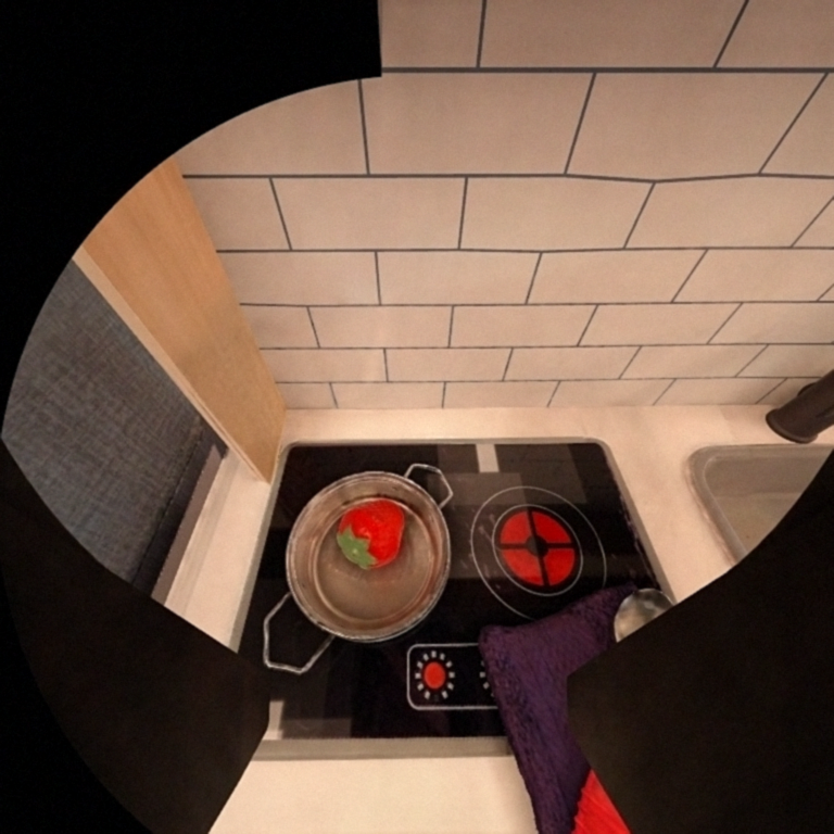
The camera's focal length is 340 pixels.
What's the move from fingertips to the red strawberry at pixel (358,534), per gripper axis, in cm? 4 cm left / 1 cm up / 12 cm forward
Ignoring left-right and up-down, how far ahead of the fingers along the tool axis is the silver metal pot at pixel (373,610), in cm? 13 cm
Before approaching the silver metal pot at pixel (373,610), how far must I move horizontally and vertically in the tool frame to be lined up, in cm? 3 cm left / 4 cm down
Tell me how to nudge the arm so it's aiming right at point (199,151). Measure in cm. 10 cm left / 20 cm up
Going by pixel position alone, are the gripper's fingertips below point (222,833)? no
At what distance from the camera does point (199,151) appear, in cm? 16 cm
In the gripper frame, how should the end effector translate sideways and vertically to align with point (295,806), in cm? 6 cm left / 11 cm down
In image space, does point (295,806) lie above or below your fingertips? below
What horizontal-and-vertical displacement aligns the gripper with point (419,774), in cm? 0 cm right / 10 cm down
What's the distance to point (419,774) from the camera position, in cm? 17 cm
